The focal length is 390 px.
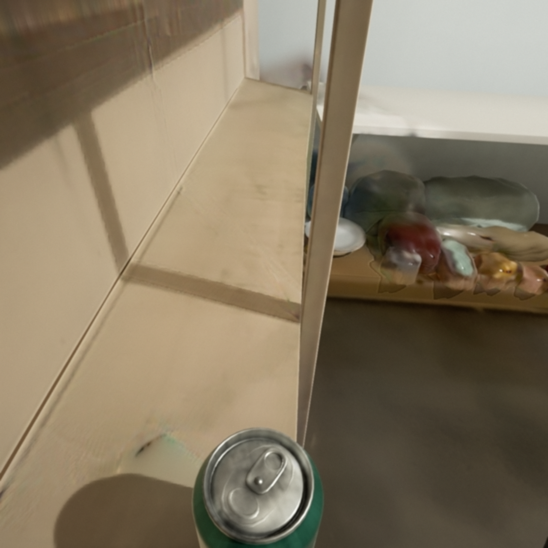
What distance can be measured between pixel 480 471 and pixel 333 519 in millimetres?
475

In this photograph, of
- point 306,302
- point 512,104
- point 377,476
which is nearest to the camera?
point 306,302

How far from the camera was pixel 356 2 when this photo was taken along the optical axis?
0.26 metres

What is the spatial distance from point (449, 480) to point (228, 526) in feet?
3.97

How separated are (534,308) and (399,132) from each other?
1.05 m

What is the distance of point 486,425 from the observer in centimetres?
128.7

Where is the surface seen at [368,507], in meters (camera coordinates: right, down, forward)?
(0.262, 0.647, 1.084)

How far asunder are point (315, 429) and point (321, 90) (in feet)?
4.35

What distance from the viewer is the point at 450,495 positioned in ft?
3.66

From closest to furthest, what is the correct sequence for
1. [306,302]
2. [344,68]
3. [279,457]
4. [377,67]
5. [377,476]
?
[279,457], [344,68], [306,302], [377,476], [377,67]

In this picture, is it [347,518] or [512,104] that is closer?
[347,518]

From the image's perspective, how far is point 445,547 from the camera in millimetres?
1017

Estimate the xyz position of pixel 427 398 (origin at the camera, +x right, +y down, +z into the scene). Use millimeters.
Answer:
(530, 432, 1358)

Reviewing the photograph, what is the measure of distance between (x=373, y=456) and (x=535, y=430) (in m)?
0.56

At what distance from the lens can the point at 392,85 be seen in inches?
70.24

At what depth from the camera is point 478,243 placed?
1773 mm

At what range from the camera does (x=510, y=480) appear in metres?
1.15

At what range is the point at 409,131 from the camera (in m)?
1.30

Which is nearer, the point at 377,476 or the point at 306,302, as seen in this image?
the point at 306,302

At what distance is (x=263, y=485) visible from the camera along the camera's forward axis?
0.19 metres

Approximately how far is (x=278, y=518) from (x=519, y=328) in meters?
1.78

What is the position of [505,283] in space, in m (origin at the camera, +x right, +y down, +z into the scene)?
(0.959, 0.038, 1.624)

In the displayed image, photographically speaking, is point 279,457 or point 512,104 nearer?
point 279,457
